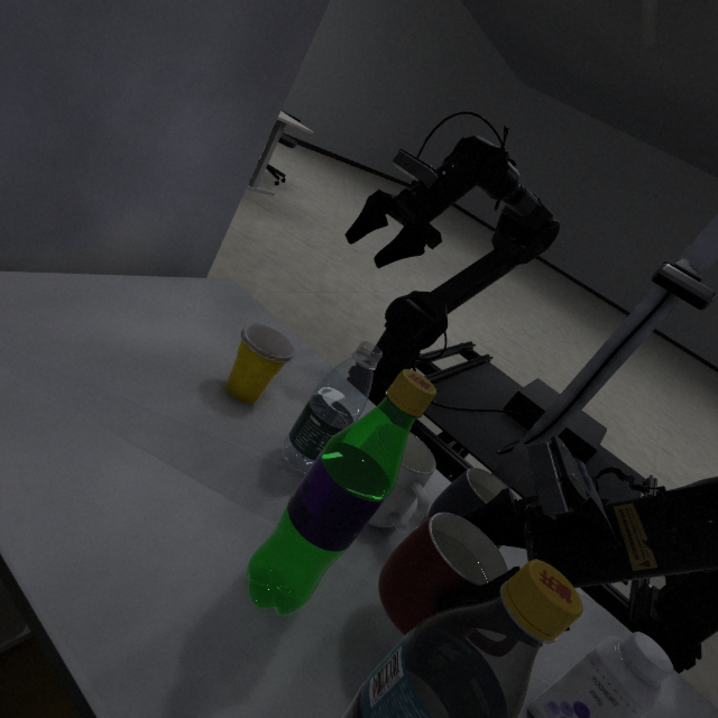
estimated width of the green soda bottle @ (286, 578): 5.9 cm
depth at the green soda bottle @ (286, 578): 42.9 cm
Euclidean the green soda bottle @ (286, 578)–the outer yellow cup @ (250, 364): 30.0 cm
